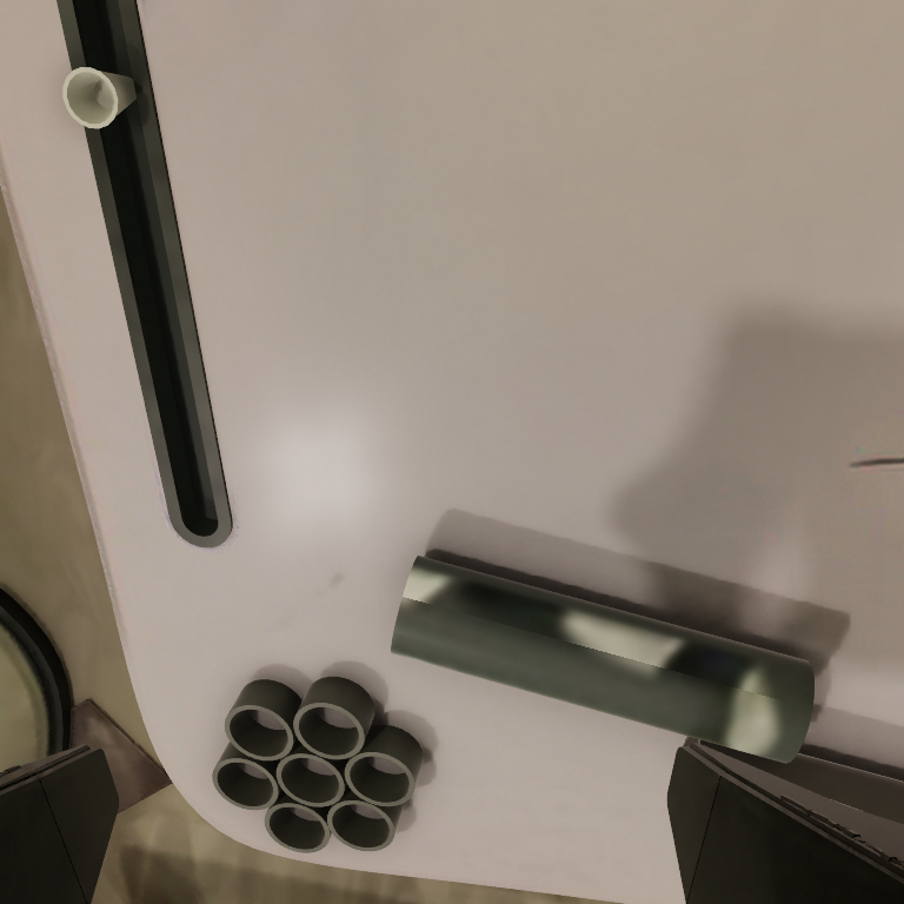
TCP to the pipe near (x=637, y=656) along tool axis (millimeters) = 123
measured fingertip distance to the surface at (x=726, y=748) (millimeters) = 217
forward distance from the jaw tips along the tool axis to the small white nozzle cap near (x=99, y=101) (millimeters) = 194
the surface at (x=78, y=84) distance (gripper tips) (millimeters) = 213
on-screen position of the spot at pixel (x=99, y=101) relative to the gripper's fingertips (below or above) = above
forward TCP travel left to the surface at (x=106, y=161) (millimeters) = 194
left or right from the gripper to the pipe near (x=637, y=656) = right
